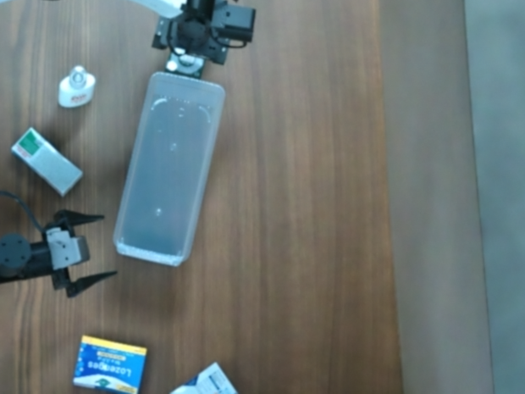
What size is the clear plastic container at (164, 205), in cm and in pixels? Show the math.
Physical span ≈ 32.7 cm
Edge pixels: (148, 260), (189, 78)
Span in the image = √((189 − 148)² + (260 − 78)²) = 187 px
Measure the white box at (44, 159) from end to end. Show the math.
Physical span ≈ 12.1 cm
Edge pixels: (20, 138), (73, 185)
Span in the image = √((73 − 20)² + (185 − 138)²) = 71 px
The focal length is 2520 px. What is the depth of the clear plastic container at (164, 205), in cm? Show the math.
Distance = focal length × physical span / span in the image = 2520 × 32.7 / 187 = 440.7 cm
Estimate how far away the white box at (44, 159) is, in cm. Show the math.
Distance = focal length × physical span / span in the image = 2520 × 12.1 / 71 = 429.5 cm
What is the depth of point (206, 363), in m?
4.257
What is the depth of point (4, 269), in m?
3.969
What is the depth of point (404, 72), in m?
4.215
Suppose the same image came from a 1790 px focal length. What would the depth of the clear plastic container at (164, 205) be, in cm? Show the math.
Distance = focal length × physical span / span in the image = 1790 × 32.7 / 187 = 313.0 cm
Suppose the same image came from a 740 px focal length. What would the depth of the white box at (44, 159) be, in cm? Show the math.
Distance = focal length × physical span / span in the image = 740 × 12.1 / 71 = 126.1 cm
